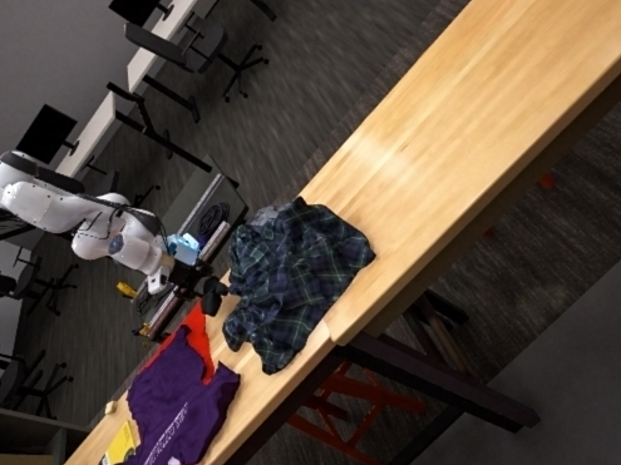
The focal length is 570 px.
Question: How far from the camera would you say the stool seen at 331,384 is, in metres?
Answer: approximately 2.12 meters

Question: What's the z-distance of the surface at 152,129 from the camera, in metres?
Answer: approximately 2.21 meters

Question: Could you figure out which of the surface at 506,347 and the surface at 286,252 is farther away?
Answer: the surface at 506,347

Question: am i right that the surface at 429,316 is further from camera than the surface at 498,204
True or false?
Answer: true

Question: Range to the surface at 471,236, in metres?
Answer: approximately 1.34 meters

